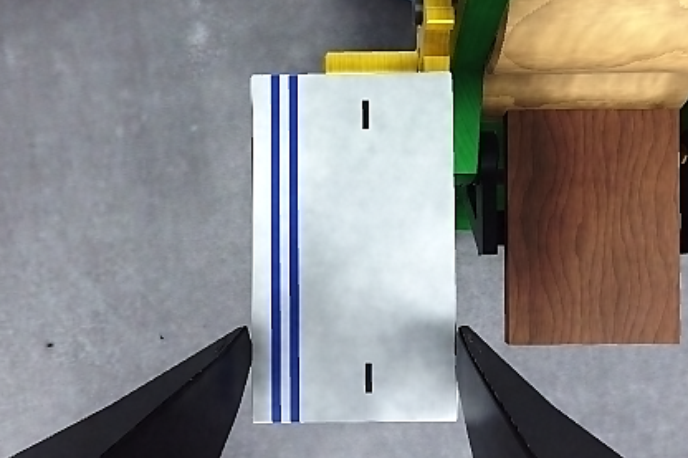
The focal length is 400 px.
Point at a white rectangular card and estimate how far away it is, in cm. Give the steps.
Position in the image: (329, 230)
Opposite edges: (351, 72), (354, 421)
Size in pixels = √((354 − 351)² + (421 − 72)²) = 349 px
Real size ≈ 9.5 cm
Depth = focal length × real size ÷ size in pixels = 400 × 9.5 ÷ 349 = 10.9 cm
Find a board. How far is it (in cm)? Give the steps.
Position in the image: (574, 189)
Opposite edges: (589, 109), (589, 345)
Size in pixels = 345 − 109 = 236 px
Real size ≈ 9.3 cm
Depth = focal length × real size ÷ size in pixels = 400 × 9.3 ÷ 236 = 15.8 cm
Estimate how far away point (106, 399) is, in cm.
25.5
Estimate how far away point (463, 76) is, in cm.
14.4
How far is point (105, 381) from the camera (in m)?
0.256
